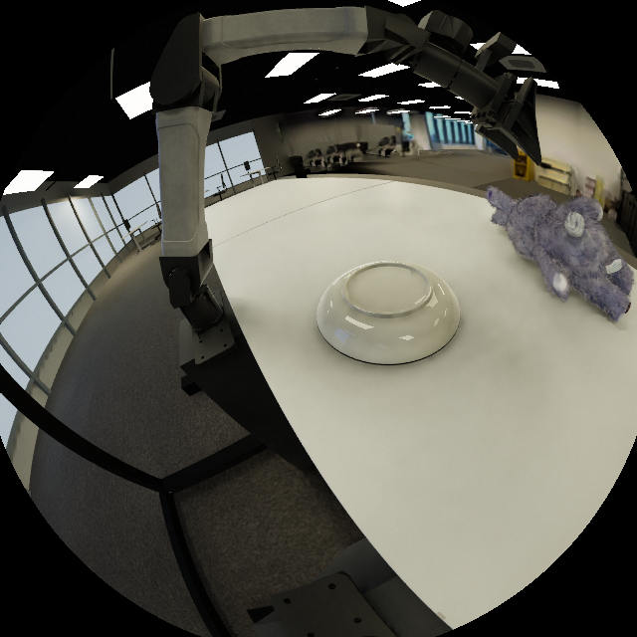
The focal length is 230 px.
<question>Less than 30 centimetres between the lens and the spot at [355, 479]? Yes or no?</question>
<answer>Yes</answer>
<question>Tell me the distance between the white plate at pixel [367, 319] and the spot at [195, 197].</question>
<answer>25.4 centimetres</answer>
<question>how far between the spot at [442, 265] and the purple plush toy at pixel [574, 252]</question>
<answer>21.2 centimetres</answer>
<question>What is the distance between the camera and the white plate at pixel [367, 319]?</question>
<answer>23.0 centimetres</answer>
<question>Which of these two is further from the camera: the purple plush toy at pixel [574, 252], the spot at [423, 213]?</question>
<answer>The spot at [423, 213]</answer>
<question>What's the depth to the spot at [195, 197]?</question>
<answer>23.8 centimetres</answer>
<question>From the camera's point of view, which is nearer: the spot at [200, 210] or the spot at [442, 265]?</question>
<answer>The spot at [200, 210]</answer>
<question>which of the spot at [455, 319] and the spot at [389, 480] does the camera see from farther away</question>
<answer>The spot at [455, 319]</answer>
